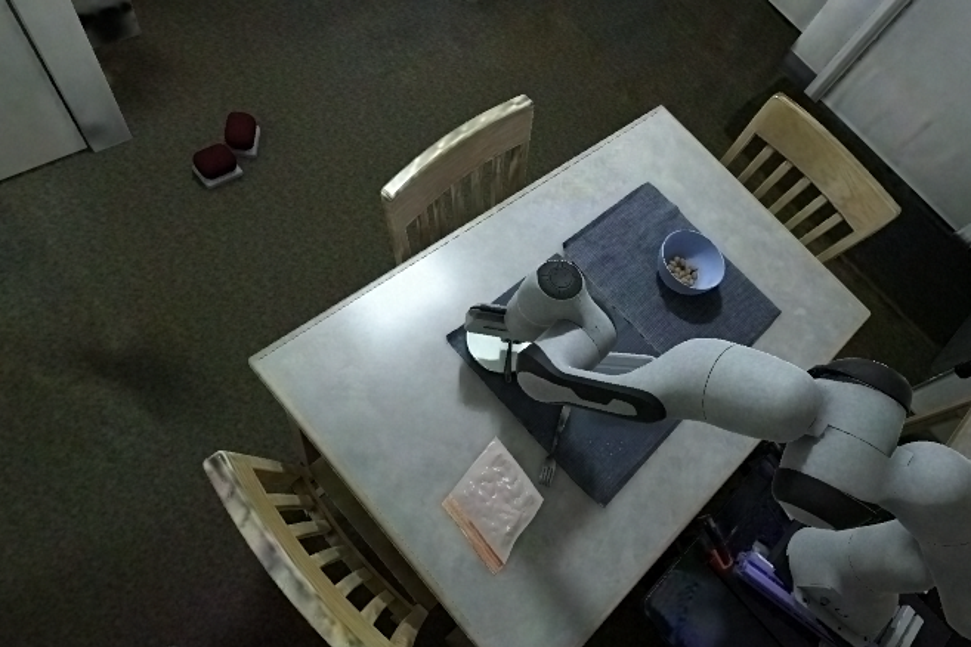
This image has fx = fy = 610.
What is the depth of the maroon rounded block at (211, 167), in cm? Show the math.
Actual size ≈ 14.4 cm
Endpoints: (196, 175), (234, 155)
Size in the image = √((234 - 196)² + (175 - 155)²) = 43 px
Depth = focal length × actual size / size in the image = 610 × 14.4 / 43 = 204.3 cm
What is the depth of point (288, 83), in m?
2.244
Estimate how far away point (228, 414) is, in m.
1.744
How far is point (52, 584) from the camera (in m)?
1.488
